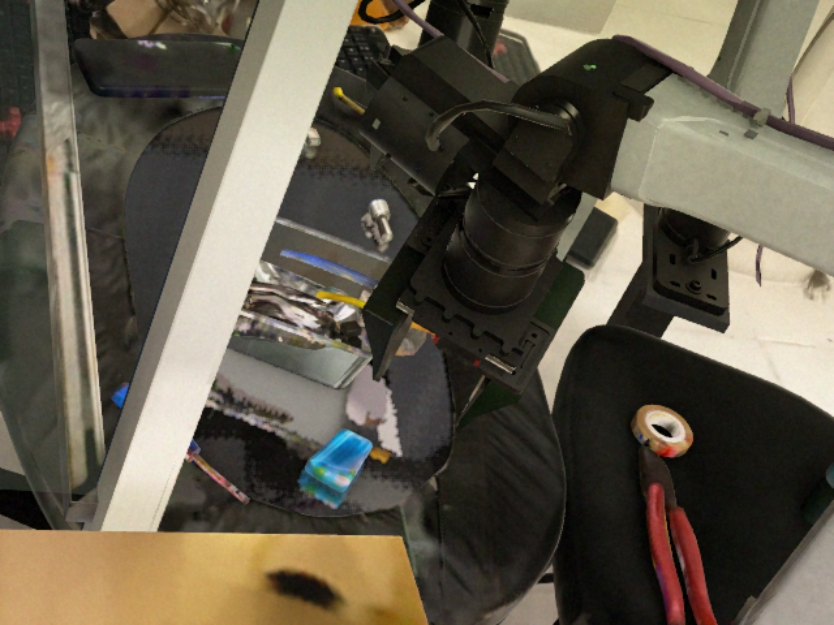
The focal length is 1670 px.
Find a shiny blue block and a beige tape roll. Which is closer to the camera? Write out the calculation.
Shiny blue block: at (336, 453), depth ≈ 114.7 cm
Beige tape roll: at (643, 418), depth ≈ 135.0 cm
Depths: 114.7 < 135.0
Closer to the camera: shiny blue block
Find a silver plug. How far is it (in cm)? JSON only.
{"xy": [382, 212], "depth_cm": 136.5}
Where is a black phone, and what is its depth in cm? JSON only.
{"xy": [218, 64], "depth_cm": 143.9}
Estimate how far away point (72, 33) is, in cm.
205.6
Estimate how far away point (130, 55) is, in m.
1.41
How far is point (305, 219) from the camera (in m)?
1.34
